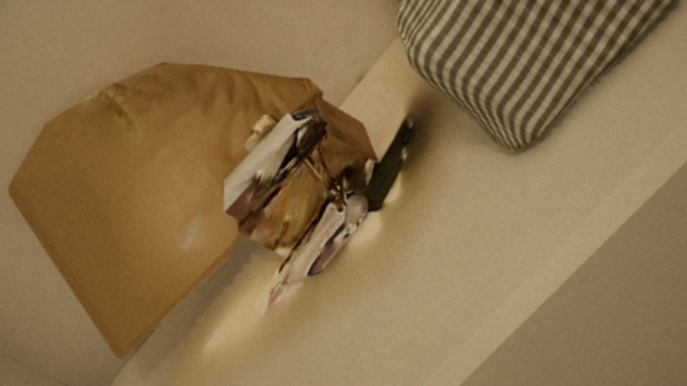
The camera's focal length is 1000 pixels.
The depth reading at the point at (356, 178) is 4.8 feet.
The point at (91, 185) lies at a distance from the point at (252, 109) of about 1.0 feet.
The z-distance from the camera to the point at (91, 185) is 5.3 feet.
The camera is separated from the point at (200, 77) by 5.2 feet.
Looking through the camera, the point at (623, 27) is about 3.5 feet away.
